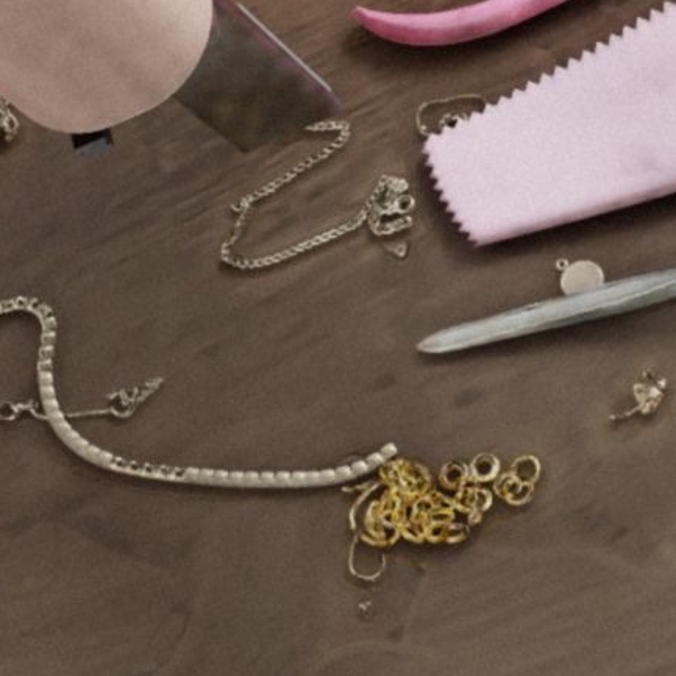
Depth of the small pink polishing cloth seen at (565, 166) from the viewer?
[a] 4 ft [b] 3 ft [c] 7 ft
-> [a] 4 ft
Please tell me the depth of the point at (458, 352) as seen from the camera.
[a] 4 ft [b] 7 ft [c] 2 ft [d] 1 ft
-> [a] 4 ft
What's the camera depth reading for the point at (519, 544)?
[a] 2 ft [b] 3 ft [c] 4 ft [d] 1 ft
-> [c] 4 ft
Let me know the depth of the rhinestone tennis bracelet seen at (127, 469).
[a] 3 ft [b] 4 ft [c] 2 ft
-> [b] 4 ft
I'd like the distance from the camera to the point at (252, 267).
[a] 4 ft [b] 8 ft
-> [a] 4 ft
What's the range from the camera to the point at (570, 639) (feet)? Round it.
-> 4 ft
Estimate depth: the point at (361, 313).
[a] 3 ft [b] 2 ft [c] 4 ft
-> [c] 4 ft
